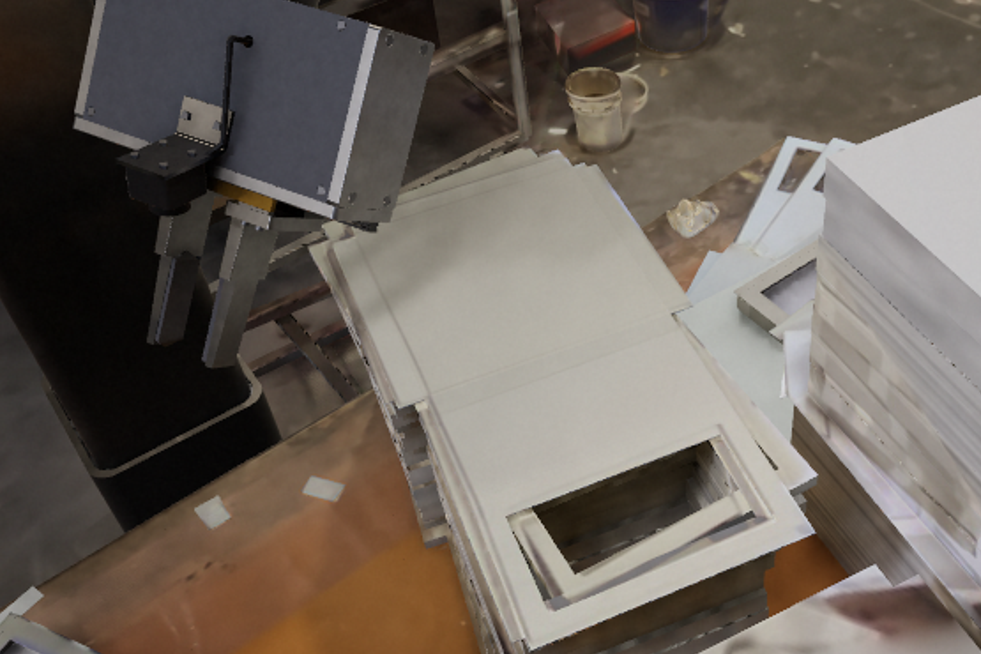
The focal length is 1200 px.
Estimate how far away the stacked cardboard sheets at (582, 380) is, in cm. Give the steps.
Physical size ≈ 13.2 cm
Opposite edges: (447, 453), (680, 328)
Size in pixels = sqrt((680 - 447)^2 + (453 - 328)^2) = 264 px
Distance from the camera = focal length * physical size / size in pixels = 1200 * 13.2 / 264 = 60.0 cm
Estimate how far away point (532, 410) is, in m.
0.566
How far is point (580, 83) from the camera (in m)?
2.463
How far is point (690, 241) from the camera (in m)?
0.868
